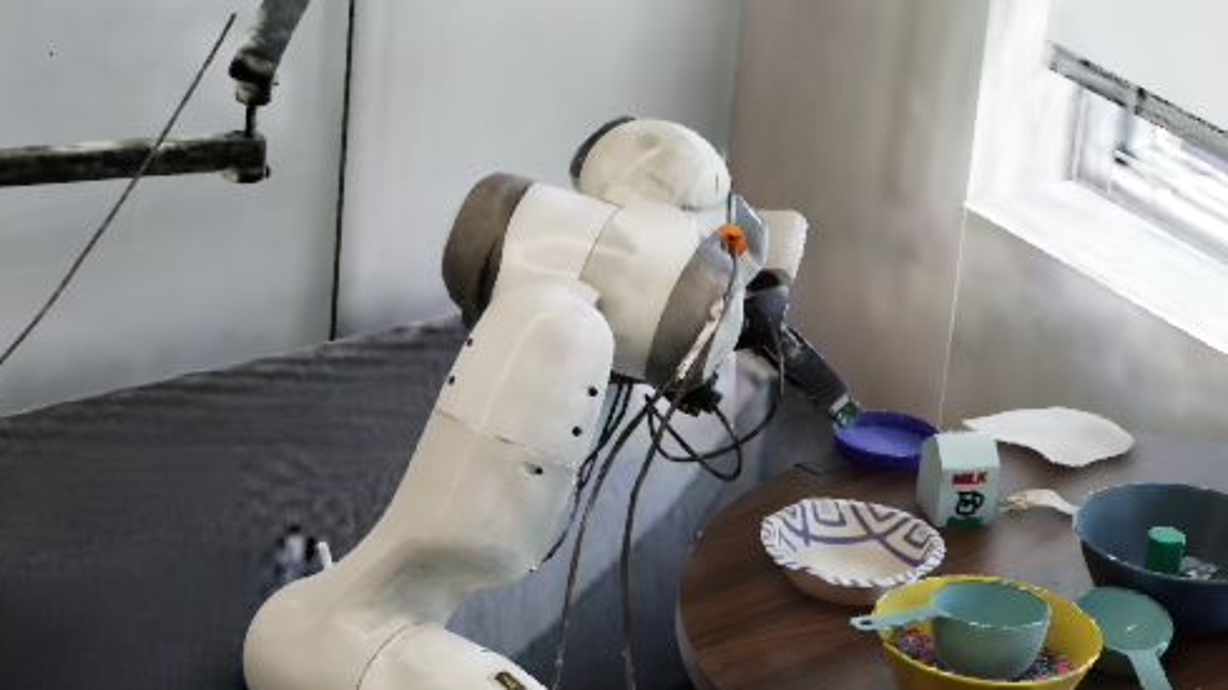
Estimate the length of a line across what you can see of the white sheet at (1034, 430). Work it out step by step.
Actual size ~ 13.7 cm
Edges: (978, 419), (1128, 449)
Size in the image = sqrt((1128 - 978)**2 + (449 - 419)**2) = 153 px
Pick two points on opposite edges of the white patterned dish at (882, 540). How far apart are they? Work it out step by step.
Actual size ~ 14.1 cm
Edges: (770, 552), (944, 552)
Size in the image = 944 - 770 = 174 px
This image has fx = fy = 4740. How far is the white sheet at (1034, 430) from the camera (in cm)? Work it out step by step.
Distance = focal length * actual size / size in the image = 4740 * 13.7 / 153 = 424.4 cm
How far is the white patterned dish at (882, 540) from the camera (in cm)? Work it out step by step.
Distance = focal length * actual size / size in the image = 4740 * 14.1 / 174 = 384.1 cm
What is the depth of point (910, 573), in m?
3.740
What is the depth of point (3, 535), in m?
4.533
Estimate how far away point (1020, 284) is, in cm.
496.8
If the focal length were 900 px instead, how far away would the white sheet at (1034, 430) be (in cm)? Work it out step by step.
Distance = focal length * actual size / size in the image = 900 * 13.7 / 153 = 80.6 cm
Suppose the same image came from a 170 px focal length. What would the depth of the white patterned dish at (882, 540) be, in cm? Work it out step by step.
Distance = focal length * actual size / size in the image = 170 * 14.1 / 174 = 13.8 cm
